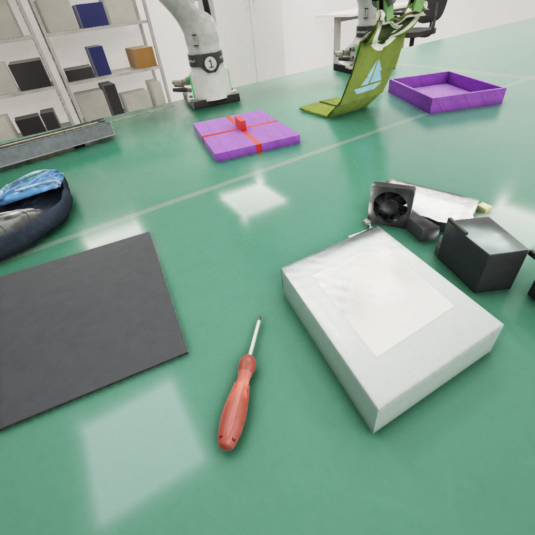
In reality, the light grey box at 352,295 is 0.155 metres wide.
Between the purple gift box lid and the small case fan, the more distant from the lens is the purple gift box lid.
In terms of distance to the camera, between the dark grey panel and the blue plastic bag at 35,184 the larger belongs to the blue plastic bag.
